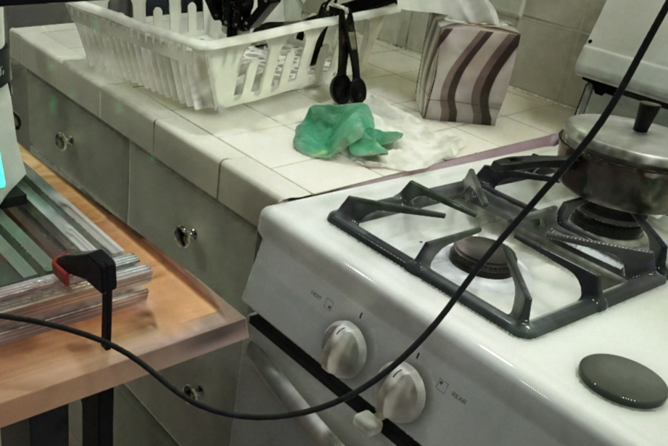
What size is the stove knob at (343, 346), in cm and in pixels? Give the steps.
Actual size ~ 5.5 cm
Edge pixels: (343, 320), (343, 378)
Size in the image = 378 - 320 = 58 px
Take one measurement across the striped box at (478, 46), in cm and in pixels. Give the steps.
Actual size ~ 14.2 cm
Edge pixels: (421, 56), (519, 39)
Size in the image = sqrt((519 - 421)**2 + (56 - 39)**2) = 99 px
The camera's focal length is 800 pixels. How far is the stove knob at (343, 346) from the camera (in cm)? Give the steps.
Distance = focal length * actual size / size in the image = 800 * 5.5 / 58 = 75.9 cm
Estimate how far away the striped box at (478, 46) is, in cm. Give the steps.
Distance = focal length * actual size / size in the image = 800 * 14.2 / 99 = 114.7 cm
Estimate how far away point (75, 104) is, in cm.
130.4
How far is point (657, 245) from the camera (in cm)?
81.9
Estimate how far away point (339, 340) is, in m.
0.752
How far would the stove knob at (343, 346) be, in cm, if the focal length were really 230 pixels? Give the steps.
Distance = focal length * actual size / size in the image = 230 * 5.5 / 58 = 21.8 cm
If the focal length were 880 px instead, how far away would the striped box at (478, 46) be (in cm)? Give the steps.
Distance = focal length * actual size / size in the image = 880 * 14.2 / 99 = 126.2 cm
